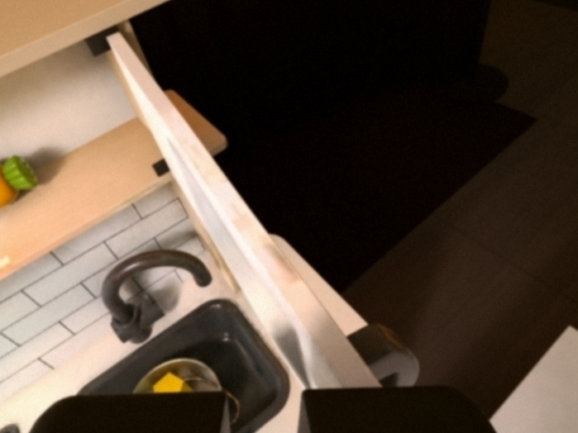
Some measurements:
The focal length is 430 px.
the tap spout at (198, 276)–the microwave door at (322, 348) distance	413 millimetres.
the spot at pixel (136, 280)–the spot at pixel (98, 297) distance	50 millimetres.
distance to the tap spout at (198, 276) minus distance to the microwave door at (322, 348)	393 millimetres.
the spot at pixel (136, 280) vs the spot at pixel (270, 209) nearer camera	The spot at pixel (136, 280).
